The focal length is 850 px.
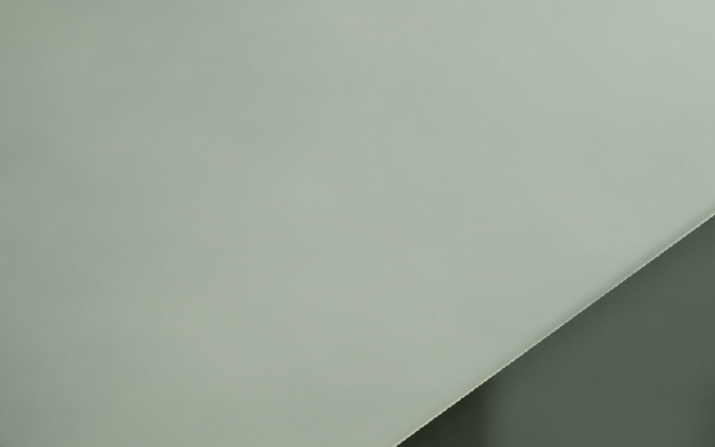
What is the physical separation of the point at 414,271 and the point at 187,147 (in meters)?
0.024

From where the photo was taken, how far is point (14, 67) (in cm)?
7.4

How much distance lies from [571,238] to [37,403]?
5.4cm

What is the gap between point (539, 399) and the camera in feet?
0.403

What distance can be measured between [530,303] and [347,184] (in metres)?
0.021

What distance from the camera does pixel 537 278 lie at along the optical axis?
0.266 feet

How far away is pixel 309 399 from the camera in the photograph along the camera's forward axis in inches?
3.30

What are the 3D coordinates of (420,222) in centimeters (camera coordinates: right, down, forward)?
(0.6, 0.0, 7.9)

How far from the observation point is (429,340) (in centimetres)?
8.2

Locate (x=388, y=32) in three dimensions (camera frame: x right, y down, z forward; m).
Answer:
(0.003, -0.017, 0.074)

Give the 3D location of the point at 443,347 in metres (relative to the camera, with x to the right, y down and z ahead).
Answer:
(0.008, 0.012, 0.083)

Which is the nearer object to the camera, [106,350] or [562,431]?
[106,350]

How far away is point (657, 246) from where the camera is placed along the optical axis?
81mm

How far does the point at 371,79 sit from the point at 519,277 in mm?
24

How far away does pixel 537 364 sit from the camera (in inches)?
4.77

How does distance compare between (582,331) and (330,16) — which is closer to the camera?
(330,16)

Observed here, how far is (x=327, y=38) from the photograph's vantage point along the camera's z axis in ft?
0.243

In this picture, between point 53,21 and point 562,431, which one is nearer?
point 53,21

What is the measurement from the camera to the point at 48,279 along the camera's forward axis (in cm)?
7.9

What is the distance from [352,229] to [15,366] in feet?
0.114

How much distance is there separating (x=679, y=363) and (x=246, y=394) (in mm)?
69
